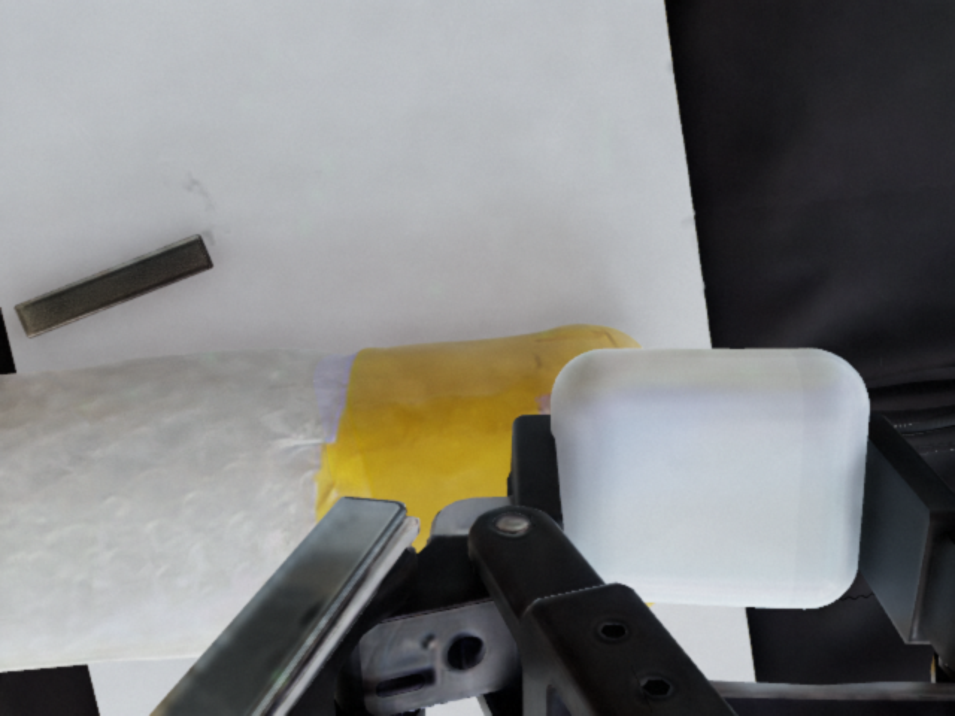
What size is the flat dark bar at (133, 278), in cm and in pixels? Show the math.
True size ≈ 5.9 cm
Endpoints: (20, 322), (207, 250)
Apparent size = sqrt((207 - 20)^2 + (322 - 250)^2) = 200 px
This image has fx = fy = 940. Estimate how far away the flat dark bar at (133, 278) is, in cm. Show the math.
Distance = focal length * true size / apparent size = 940 * 5.9 / 200 = 27.7 cm
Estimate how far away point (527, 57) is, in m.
0.255
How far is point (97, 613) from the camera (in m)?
0.220
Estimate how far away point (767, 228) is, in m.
0.261
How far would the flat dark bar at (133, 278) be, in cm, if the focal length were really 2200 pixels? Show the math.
Distance = focal length * true size / apparent size = 2200 * 5.9 / 200 = 64.9 cm
